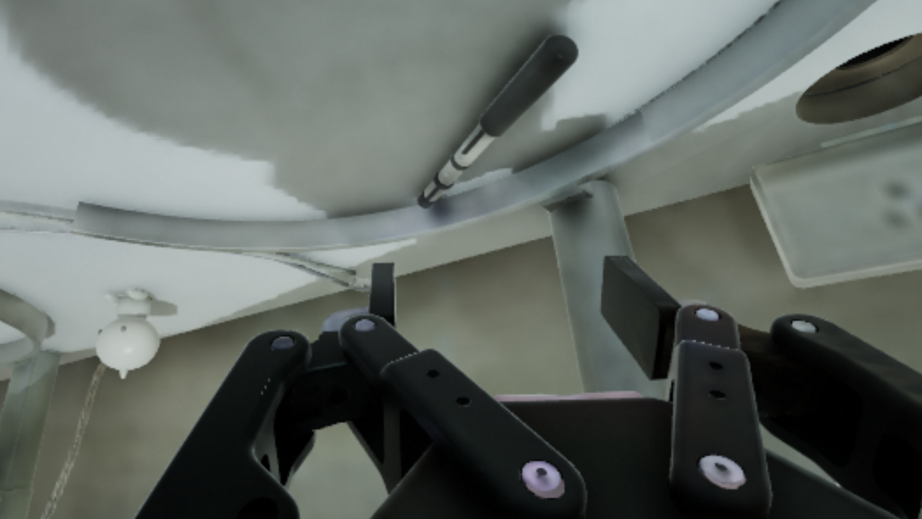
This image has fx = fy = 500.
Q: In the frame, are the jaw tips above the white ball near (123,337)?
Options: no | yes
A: yes
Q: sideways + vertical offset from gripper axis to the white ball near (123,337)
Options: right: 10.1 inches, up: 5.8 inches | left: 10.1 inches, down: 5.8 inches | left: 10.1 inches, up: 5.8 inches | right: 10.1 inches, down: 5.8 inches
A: left: 10.1 inches, down: 5.8 inches
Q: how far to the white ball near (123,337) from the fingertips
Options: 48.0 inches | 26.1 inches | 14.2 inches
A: 14.2 inches
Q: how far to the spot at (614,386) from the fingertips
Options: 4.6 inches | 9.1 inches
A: 4.6 inches
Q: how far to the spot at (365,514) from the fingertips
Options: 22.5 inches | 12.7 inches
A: 12.7 inches
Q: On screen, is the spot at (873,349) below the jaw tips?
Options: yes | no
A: yes
